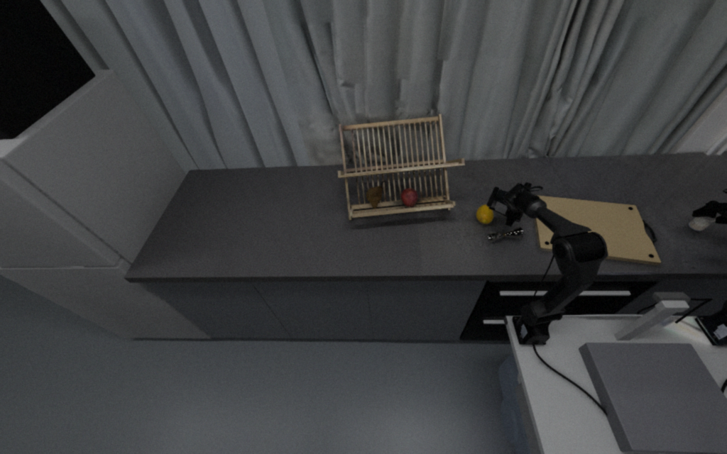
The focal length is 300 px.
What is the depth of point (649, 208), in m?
1.188
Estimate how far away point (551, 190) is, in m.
1.289
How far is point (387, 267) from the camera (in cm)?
111.0
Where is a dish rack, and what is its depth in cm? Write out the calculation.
Position in the image: (451, 164)
Edge pixels: (337, 172), (464, 159)
Size in pixels = √((464 − 337)² + (172 − 159)²) = 128 px
Physical size ≈ 44.8 cm
Depth = focal length × physical size / size in pixels = 300 × 44.8 / 128 = 105.0 cm
